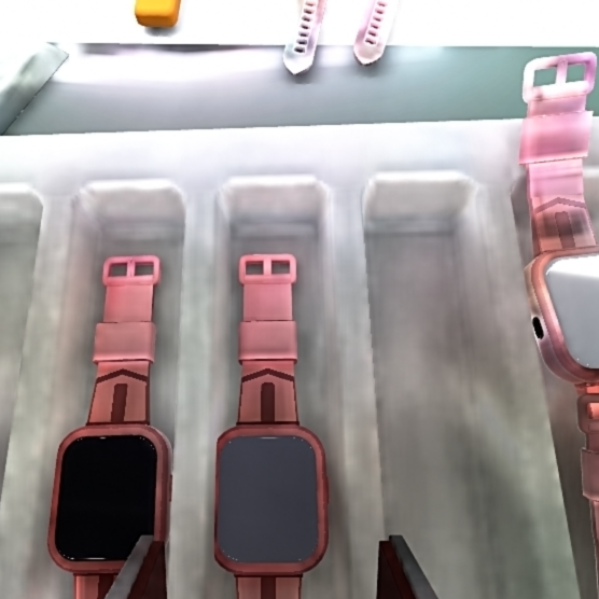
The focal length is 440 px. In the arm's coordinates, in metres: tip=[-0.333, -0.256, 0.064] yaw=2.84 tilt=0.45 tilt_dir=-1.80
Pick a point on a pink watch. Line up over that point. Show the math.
Pink watch: at (270, 486)
Going straight down, the gripper lands at: (275, 552)
Gap right in the picture ≈ -0.001 m
Gap up in the picture ≈ 0.022 m
Picture right, in the arm's axes = (cos(yaw), sin(yaw)) = (cos(2.84), sin(2.84)) = (-0.955, 0.297)
Picture up, in the arm's axes = (-sin(yaw), cos(yaw)) = (-0.297, -0.955)
Move = gap right · picture right + gap up · picture up = -0.001 · (-0.955, 0.297) + 0.022 · (-0.297, -0.955) = (-0.006, -0.021) m
Target = tip + move = (-0.333, -0.256) + (-0.006, -0.021) = (-0.339, -0.277) m
Length of the move = √((-0.006)² + (-0.021)²) = 0.022 m
Lined up to begin with (within 0.02 m)? 0.022 ≥ 0.02, so no
